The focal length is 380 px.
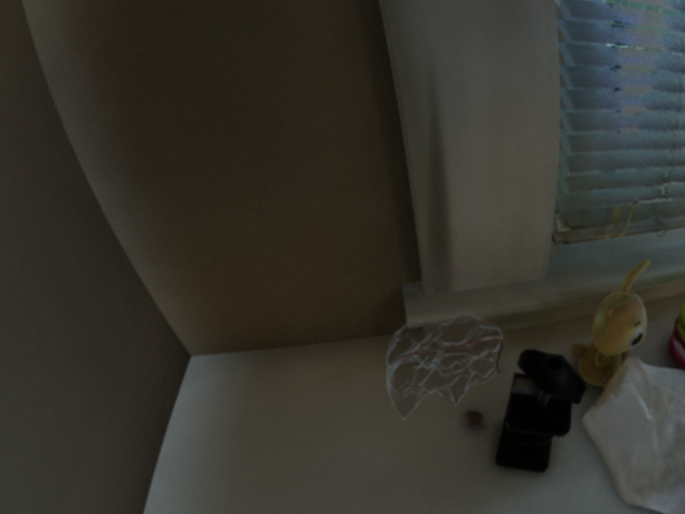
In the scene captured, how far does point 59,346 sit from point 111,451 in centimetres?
11.0

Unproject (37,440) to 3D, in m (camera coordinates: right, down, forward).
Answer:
(-0.236, 0.135, 0.199)

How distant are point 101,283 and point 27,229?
0.100 metres

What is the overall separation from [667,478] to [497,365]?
7.70 inches

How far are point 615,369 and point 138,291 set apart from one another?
488 millimetres

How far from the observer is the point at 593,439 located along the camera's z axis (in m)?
0.253

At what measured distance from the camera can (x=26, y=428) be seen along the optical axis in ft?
0.631

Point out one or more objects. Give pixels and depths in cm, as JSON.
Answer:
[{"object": "clear plastic bag", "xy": [445, 344], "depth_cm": 27.9}, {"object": "black clamp", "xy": [541, 421], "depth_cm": 21.9}]

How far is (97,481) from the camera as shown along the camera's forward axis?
244 millimetres

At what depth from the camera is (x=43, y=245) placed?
0.823 feet

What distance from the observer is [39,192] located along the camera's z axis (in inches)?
9.88

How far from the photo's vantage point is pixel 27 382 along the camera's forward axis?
0.680 ft

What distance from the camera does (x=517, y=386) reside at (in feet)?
0.815

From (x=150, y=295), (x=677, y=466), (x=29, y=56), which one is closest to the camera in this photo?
(x=677, y=466)

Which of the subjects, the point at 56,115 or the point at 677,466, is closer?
the point at 677,466

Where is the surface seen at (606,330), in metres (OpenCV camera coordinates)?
(0.213, 0.057, 0.250)

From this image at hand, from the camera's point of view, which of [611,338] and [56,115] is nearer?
[611,338]

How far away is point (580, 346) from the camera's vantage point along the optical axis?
30.5cm
